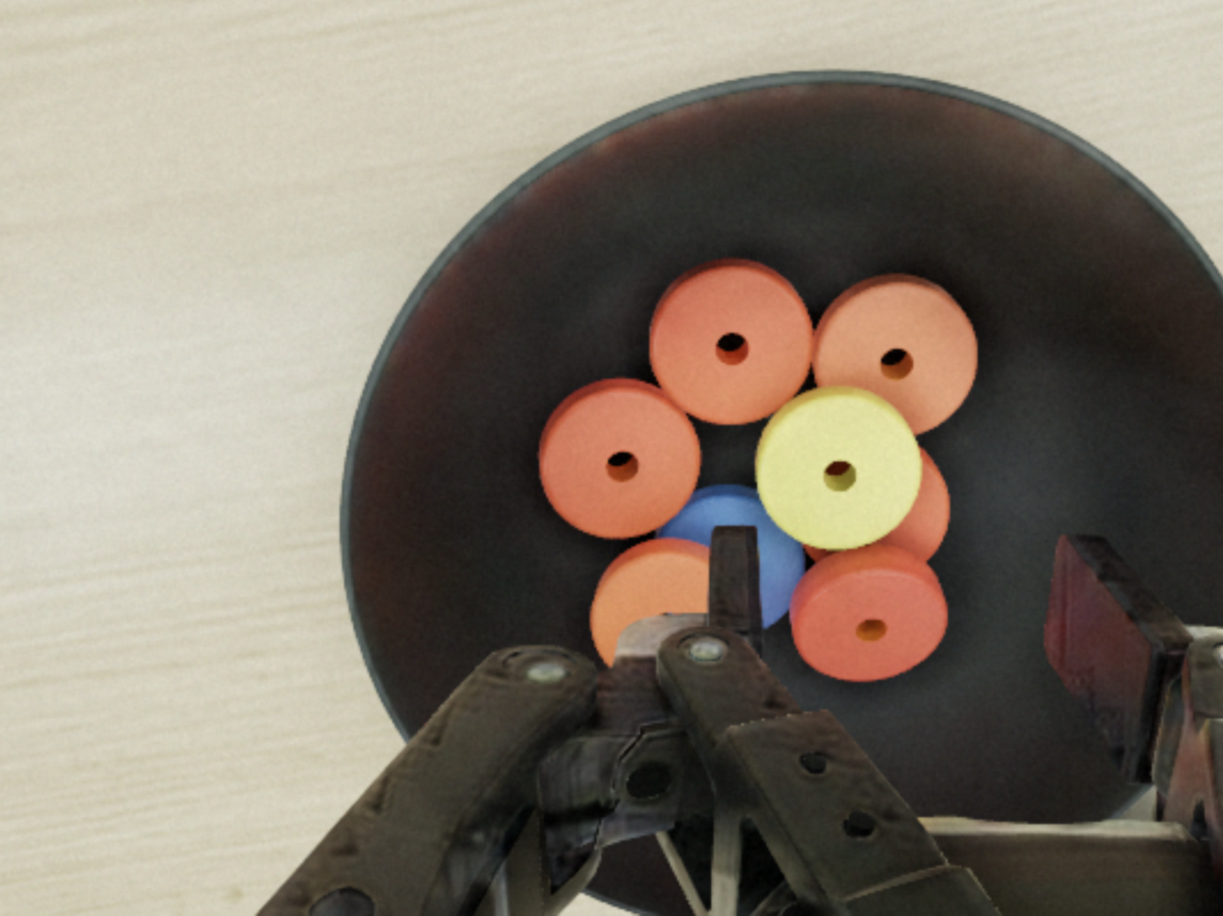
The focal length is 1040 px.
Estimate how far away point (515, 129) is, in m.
0.227
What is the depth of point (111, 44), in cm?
21.7
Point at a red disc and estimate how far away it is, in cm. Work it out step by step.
Location: (905, 609)
Edge pixels: (792, 632), (942, 594)
Apparent size = sqrt((942 - 792)^2 + (632 - 594)^2) = 155 px
Physical size: about 3.6 cm
Distance from the camera = focal length * physical size / apparent size = 1040 * 3.6 / 155 = 24.2 cm
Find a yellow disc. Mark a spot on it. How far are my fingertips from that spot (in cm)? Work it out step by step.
Where the fingertips would meet: pixel (898, 576), depth: about 17.3 cm
Yellow disc: pixel (861, 494), depth: about 23.1 cm
Forward = object depth - fingertip depth = 23.1 - 17.3 = 5.8 cm
Right of the fingertips: about 0.1 cm
Down from the fingertips: about -1.1 cm
Straight-line distance = sqrt(forward^2 + right^2 + down^2) = sqrt(5.8^2 + 0.1^2 + (-1.1)^2) = 5.9 cm
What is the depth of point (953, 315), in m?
0.227
